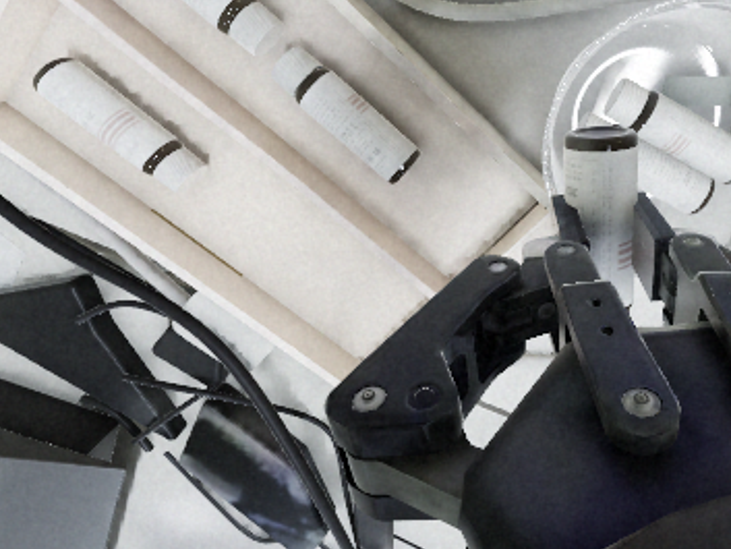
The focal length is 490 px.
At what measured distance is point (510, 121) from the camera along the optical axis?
248mm

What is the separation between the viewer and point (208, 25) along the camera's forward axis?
0.276 metres

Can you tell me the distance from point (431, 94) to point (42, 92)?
0.189 meters

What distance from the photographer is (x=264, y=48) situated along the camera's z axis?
260 mm

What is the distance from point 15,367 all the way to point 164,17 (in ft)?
0.891

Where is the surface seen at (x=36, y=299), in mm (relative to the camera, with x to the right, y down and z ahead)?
(-177, 10, 374)

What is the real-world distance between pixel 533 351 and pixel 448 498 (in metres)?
0.248

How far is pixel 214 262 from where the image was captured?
13.29 inches

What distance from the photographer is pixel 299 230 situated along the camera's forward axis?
0.317 m

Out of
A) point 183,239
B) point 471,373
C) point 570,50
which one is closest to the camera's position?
point 471,373

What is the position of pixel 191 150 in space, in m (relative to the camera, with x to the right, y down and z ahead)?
(-0.084, -0.072, 0.313)

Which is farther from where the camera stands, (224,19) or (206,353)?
(206,353)

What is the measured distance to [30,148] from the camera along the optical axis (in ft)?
1.050

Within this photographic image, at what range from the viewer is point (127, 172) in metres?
0.332

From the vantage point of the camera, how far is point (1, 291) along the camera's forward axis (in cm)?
39.0

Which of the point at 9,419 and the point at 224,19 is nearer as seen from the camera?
the point at 224,19

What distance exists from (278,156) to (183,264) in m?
0.088

